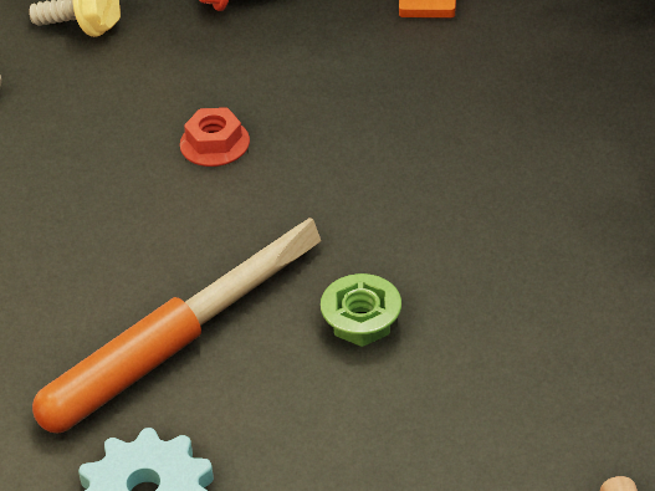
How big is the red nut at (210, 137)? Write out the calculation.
Physical size ≈ 3.3 cm
Opposite edges: (181, 137), (249, 137)
Size in pixels = 249 − 181 = 68 px
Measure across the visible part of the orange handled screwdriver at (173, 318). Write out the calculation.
Physical size ≈ 2.0 cm
Opposite edges: (163, 304), (190, 342)
Size in pixels = √((190 − 163)² + (342 − 304)²) = 47 px
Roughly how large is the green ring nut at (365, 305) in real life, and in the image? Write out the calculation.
Physical size ≈ 3.4 cm
Opposite edges: (329, 324), (397, 290)
Size in pixels = √((397 − 329)² + (324 − 290)²) = 76 px
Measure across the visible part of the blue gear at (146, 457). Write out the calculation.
Physical size ≈ 2.1 cm
Opposite edges: (146, 428), (146, 482)
Size in pixels = 482 − 428 = 54 px
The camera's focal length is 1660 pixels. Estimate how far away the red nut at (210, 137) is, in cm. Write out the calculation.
Depth = focal length × physical size / size in pixels = 1660 × 3.3 / 68 = 80.6 cm
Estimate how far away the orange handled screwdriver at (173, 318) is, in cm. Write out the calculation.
Depth = focal length × physical size / size in pixels = 1660 × 2.0 / 47 = 70.6 cm
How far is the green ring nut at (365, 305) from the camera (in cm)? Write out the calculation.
Depth = focal length × physical size / size in pixels = 1660 × 3.4 / 76 = 74.3 cm
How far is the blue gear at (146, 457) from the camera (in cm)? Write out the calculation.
Depth = focal length × physical size / size in pixels = 1660 × 2.1 / 54 = 64.6 cm
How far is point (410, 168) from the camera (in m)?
0.788
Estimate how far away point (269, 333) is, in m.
0.714
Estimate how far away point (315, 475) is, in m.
0.654
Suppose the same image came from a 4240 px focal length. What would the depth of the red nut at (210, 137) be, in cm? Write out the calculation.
Depth = focal length × physical size / size in pixels = 4240 × 3.3 / 68 = 205.8 cm
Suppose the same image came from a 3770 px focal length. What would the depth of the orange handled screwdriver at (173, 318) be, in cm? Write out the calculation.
Depth = focal length × physical size / size in pixels = 3770 × 2.0 / 47 = 160.4 cm
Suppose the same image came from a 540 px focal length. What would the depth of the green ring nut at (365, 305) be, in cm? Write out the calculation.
Depth = focal length × physical size / size in pixels = 540 × 3.4 / 76 = 24.2 cm
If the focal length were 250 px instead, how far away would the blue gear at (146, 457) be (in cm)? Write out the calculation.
Depth = focal length × physical size / size in pixels = 250 × 2.1 / 54 = 9.7 cm
